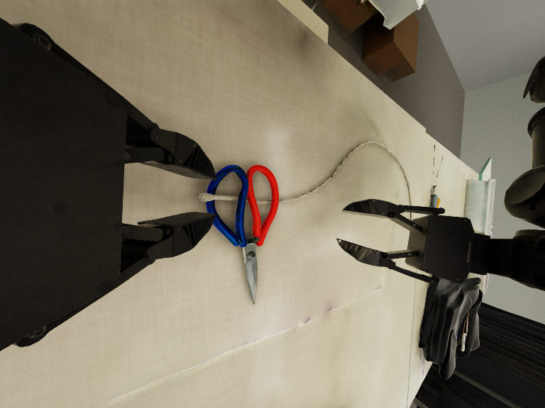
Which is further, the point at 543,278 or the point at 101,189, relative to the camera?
the point at 543,278

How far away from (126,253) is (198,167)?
77 mm

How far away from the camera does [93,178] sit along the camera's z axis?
60 millimetres

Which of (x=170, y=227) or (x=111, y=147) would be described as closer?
(x=111, y=147)

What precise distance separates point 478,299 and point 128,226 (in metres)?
1.621

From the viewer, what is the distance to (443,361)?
0.744 metres

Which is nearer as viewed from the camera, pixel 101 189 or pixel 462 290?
pixel 101 189

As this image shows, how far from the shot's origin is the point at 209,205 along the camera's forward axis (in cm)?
20.0

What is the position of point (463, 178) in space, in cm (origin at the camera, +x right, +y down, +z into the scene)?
(132.7, -18.0, 122.9)

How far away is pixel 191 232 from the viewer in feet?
0.468

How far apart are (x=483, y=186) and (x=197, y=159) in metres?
1.895

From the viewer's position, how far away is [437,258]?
0.221 meters

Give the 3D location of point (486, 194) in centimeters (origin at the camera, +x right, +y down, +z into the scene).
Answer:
(149.2, -6.7, 123.1)

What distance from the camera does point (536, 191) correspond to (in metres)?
0.216

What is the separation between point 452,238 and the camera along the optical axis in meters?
0.220

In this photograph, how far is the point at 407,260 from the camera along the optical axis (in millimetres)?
266

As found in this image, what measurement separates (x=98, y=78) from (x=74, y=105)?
3.1 centimetres
